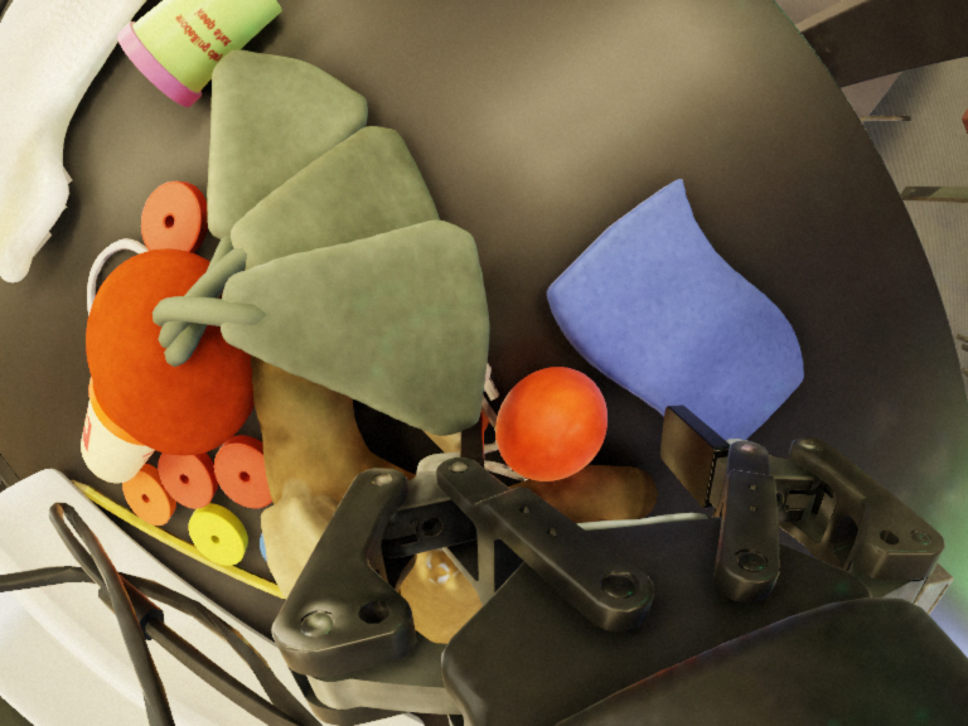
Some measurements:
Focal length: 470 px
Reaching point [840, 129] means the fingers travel 0.145 m to the right, 0.134 m up and 0.033 m forward.
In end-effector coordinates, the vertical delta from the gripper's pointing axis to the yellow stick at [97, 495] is 0.068 m down.
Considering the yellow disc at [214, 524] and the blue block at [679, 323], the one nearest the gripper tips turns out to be the blue block.
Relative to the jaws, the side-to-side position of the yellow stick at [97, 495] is 0.269 m to the left.
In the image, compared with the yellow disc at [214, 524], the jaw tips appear higher.
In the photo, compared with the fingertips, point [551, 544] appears lower.
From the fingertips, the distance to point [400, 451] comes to 0.082 m.
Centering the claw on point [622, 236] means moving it 0.018 m to the right and 0.068 m up.
